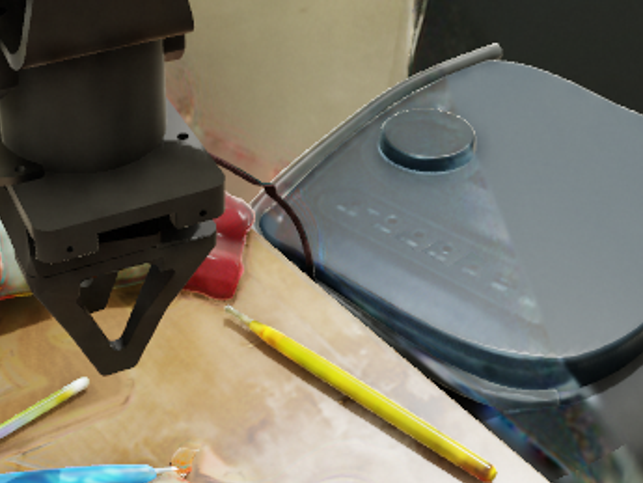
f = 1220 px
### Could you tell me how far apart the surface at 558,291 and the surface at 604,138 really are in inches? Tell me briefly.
Around 6.8 inches.

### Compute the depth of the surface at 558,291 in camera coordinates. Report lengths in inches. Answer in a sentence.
The depth is 28.5 inches.

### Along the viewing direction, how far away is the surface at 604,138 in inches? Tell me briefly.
33.6 inches, roughly.

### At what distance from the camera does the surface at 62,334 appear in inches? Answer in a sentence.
I'd estimate 22.6 inches.

